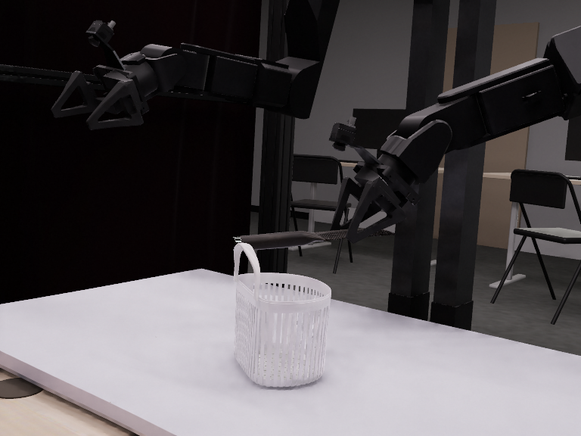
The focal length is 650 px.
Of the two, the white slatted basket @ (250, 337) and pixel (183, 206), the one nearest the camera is the white slatted basket @ (250, 337).
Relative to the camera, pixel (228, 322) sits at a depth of 90.0cm.
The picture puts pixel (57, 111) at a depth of 99.4cm.
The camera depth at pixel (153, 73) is 101.1cm.
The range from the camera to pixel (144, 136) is 204.4cm.
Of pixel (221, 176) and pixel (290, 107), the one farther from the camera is pixel (221, 176).
